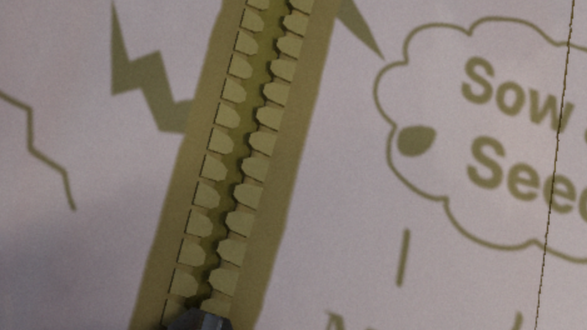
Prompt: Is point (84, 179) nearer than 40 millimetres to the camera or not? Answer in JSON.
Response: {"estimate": false}

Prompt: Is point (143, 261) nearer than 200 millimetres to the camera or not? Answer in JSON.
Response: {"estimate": true}

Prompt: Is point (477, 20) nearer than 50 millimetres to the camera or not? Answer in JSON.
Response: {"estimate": false}

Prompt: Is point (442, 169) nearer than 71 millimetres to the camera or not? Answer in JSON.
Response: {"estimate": false}

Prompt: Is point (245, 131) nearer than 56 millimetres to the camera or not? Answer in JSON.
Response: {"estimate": false}

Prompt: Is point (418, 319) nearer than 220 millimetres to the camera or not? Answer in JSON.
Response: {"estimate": true}

